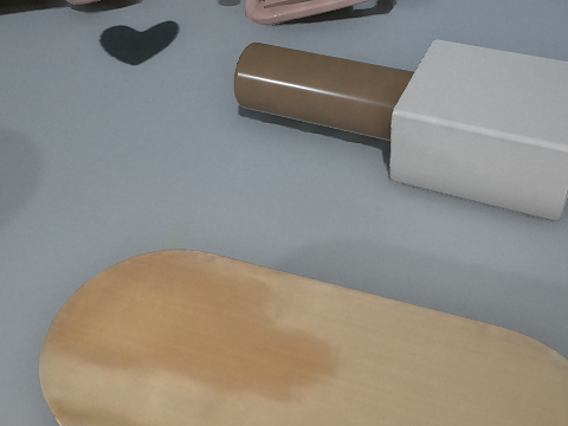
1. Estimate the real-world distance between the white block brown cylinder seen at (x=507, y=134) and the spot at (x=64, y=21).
Best guess: 15.1 cm.
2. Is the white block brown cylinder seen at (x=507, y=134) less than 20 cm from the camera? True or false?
True
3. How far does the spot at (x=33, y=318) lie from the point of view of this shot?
14.7 cm, roughly.
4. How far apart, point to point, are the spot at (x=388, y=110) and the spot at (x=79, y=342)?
Approximately 8.6 cm.
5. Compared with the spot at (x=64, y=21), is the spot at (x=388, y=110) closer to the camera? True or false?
True
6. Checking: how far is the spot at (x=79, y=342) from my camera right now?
11.3 cm.
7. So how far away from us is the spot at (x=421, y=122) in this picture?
Somewhere near 15.0 cm.
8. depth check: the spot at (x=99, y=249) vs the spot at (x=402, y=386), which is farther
I'd go with the spot at (x=99, y=249).
